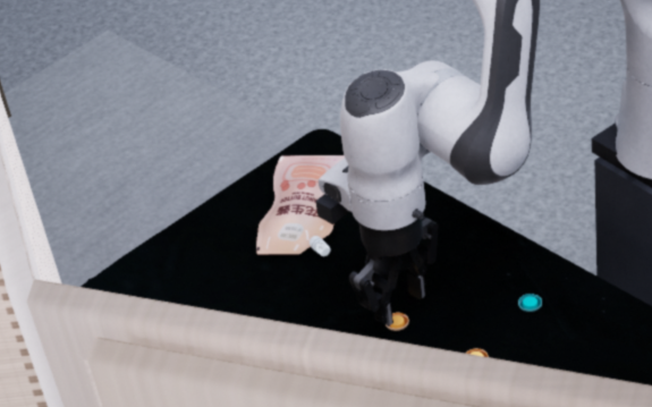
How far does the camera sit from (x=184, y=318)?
3.009 feet

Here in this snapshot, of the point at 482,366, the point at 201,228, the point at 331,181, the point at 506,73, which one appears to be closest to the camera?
the point at 482,366

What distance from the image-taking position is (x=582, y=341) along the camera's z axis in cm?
218.9

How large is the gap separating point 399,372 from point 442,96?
1.19 m

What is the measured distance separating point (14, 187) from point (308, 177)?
55.38 inches

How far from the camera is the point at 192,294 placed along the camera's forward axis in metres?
2.33

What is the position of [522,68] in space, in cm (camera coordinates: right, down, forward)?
(21.7, -14.9, 198.7)

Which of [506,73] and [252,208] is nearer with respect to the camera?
[506,73]

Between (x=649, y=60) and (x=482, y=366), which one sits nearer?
(x=482, y=366)

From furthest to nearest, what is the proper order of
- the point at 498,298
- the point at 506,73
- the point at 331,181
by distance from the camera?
the point at 498,298 > the point at 331,181 > the point at 506,73

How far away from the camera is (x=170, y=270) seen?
2375 mm

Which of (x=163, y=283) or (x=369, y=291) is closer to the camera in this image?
(x=369, y=291)

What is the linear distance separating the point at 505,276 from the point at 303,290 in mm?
260

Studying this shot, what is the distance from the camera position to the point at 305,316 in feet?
7.47

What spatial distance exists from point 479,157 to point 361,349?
1132mm

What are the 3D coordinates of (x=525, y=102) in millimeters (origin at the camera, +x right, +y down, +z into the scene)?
(223, -113, 2011)

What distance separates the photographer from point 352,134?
201.5 centimetres

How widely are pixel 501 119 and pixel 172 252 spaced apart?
0.59 m

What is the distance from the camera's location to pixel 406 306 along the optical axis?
7.452 ft

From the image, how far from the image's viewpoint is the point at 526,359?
2.18 m

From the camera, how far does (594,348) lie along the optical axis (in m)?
2.18

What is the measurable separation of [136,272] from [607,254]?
0.67 m

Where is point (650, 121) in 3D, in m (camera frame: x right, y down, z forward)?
(0.423, -0.106, 2.340)
